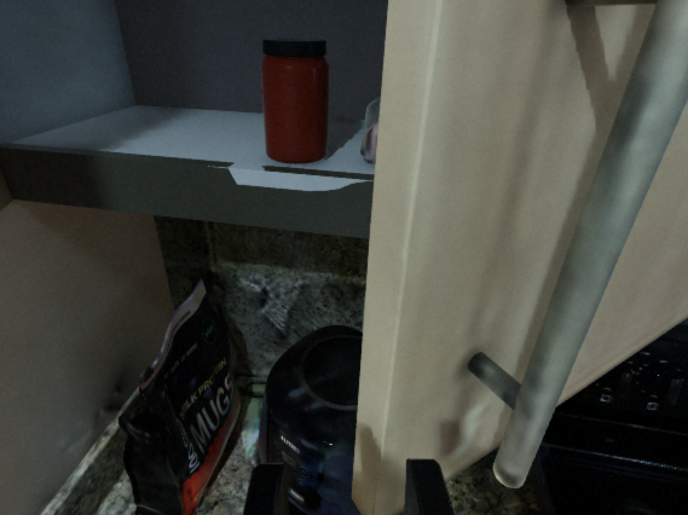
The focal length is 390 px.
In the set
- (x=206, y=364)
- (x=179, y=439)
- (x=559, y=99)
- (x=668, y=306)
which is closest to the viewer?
(x=559, y=99)

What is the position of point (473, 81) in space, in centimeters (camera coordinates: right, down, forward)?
(3.1, -4.3, 9.4)

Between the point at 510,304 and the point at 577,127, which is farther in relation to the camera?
the point at 510,304

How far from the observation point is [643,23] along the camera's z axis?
11.8 cm

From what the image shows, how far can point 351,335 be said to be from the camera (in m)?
0.682

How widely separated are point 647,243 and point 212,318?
74.7cm

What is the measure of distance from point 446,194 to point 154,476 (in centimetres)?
76.7

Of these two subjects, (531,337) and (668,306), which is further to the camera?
(668,306)

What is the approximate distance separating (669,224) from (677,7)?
172 mm

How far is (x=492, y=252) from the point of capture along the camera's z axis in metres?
0.135

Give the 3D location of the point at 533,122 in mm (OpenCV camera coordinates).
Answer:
(55, -40, 113)

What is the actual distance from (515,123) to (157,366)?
65.8 cm

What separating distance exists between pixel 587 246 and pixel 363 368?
0.088m

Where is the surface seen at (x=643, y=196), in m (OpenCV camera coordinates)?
(0.073, -0.015, 0.097)

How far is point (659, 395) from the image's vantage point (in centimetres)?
67.7

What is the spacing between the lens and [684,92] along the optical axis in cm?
8.4

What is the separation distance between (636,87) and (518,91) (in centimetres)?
2.6

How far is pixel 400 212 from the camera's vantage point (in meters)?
0.109

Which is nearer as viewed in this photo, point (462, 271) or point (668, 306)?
point (462, 271)

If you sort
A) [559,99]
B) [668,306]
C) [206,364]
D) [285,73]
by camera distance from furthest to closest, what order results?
[206,364] → [285,73] → [668,306] → [559,99]

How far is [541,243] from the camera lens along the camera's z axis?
14.9 centimetres

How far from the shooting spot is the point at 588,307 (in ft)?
0.375

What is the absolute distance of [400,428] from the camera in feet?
0.522
